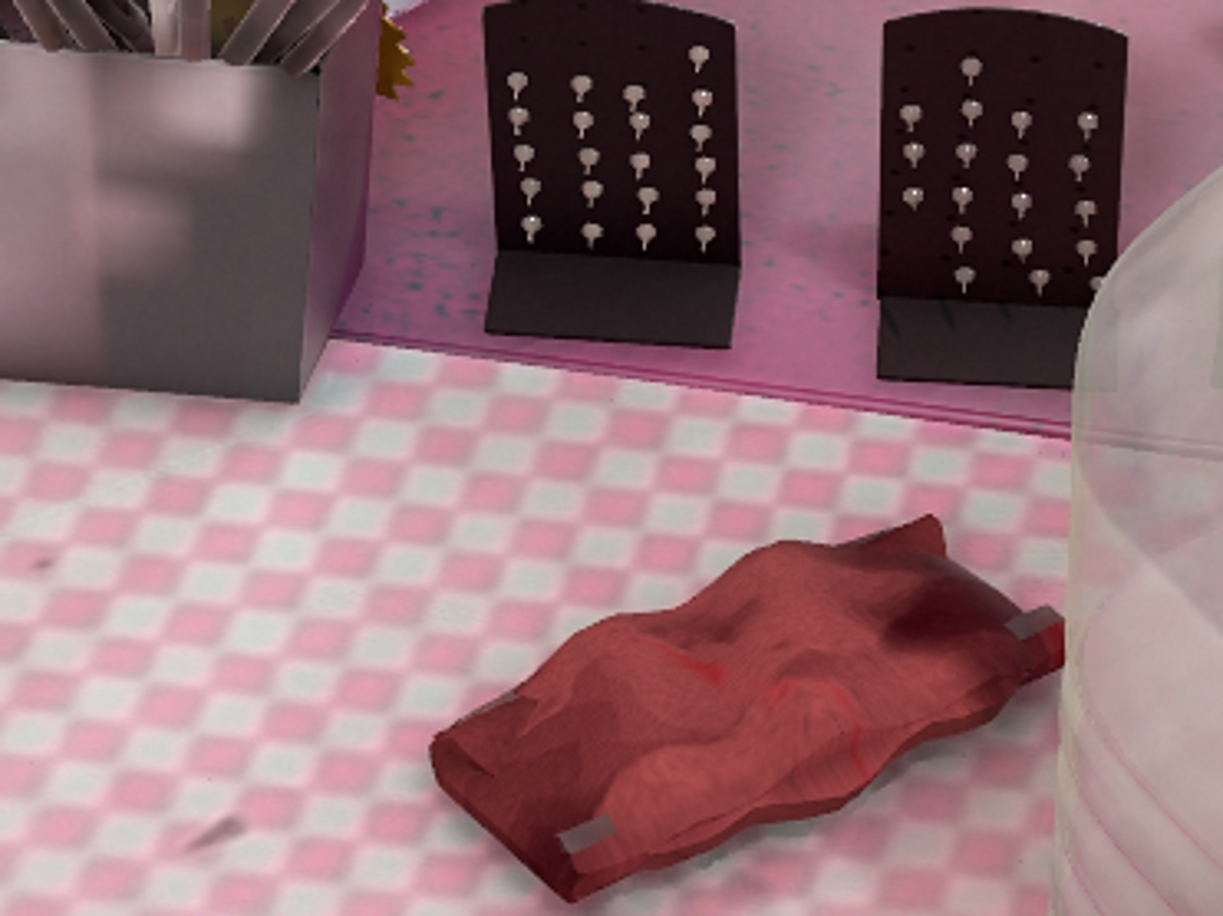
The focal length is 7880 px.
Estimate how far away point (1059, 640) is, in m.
1.786
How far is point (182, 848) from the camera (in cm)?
176.0
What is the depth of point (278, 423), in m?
1.880
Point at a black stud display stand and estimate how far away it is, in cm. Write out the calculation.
Pixel: (1013, 245)
Opposite edges: (880, 196), (1120, 201)
Span in pixels = √((1120 − 880)² + (201 − 196)²) = 240 px
Real span ≈ 5.7 cm
Distance = focal length × real span / span in pixels = 7880 × 5.7 / 240 = 187.2 cm
